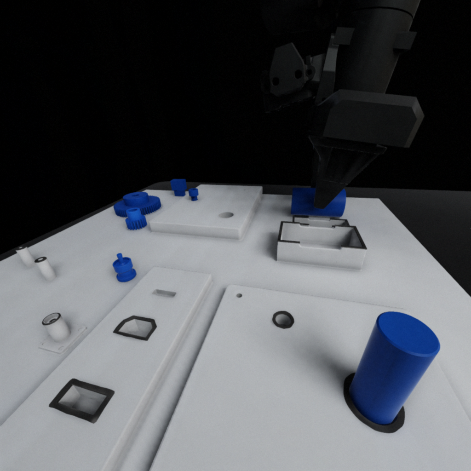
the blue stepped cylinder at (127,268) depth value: 17 cm
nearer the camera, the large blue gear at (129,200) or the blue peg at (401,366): The blue peg
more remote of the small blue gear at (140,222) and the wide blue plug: The wide blue plug
